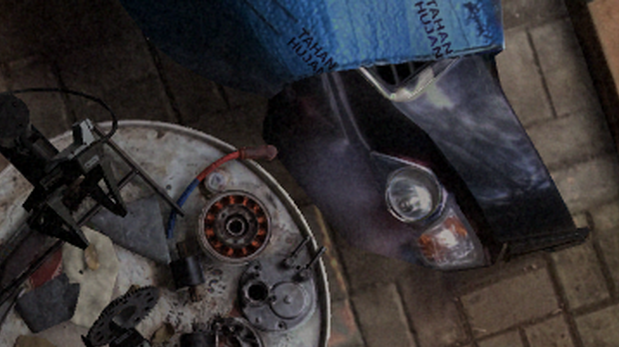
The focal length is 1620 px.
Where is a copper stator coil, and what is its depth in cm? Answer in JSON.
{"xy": [236, 239], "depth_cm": 236.4}
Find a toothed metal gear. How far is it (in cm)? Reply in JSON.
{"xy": [146, 299], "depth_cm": 219.7}
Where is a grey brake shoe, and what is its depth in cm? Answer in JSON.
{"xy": [248, 344], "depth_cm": 235.2}
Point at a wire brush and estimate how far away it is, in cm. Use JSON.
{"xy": [26, 256], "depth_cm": 232.6}
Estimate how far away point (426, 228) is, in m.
2.954
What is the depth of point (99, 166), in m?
2.152
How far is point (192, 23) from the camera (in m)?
2.843
